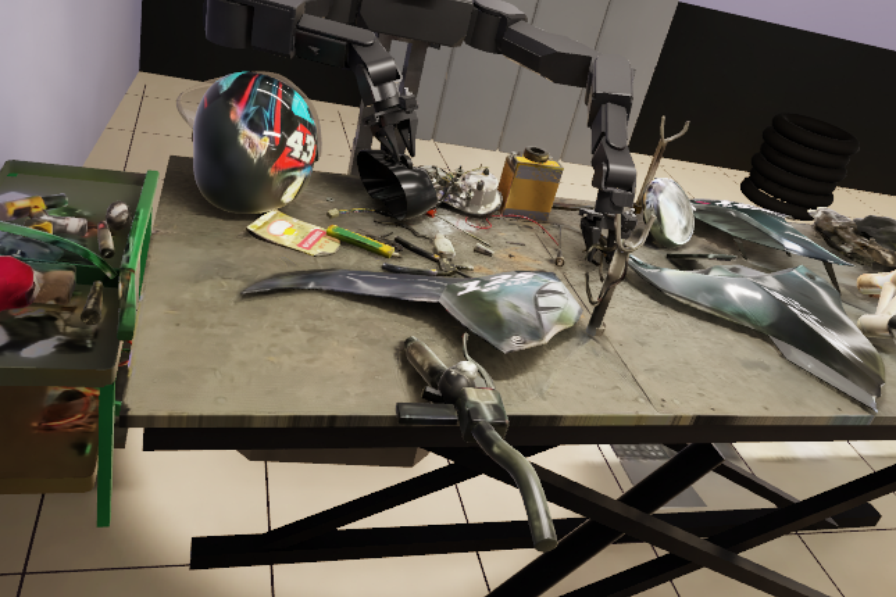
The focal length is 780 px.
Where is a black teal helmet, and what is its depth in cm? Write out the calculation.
Pixel: (250, 167)
Edge pixels: (237, 72), (272, 209)
Apparent size = √((272 - 237)² + (209 - 72)²) = 141 px
True size ≈ 26.2 cm
Distance from the camera = focal length · true size / apparent size = 780 · 26.2 / 141 = 144.9 cm
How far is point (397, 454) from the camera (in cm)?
234.4
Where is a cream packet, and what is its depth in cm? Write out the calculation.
Pixel: (282, 235)
Edge pixels: (255, 220), (338, 248)
Apparent size = √((338 - 255)² + (248 - 220)²) = 88 px
True size ≈ 15.8 cm
Distance from the camera = focal length · true size / apparent size = 780 · 15.8 / 88 = 140.0 cm
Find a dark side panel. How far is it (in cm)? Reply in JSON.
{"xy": [781, 306], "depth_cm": 149.7}
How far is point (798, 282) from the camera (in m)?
1.60
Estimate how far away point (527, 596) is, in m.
1.98
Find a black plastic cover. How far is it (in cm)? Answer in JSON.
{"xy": [392, 185], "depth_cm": 168.9}
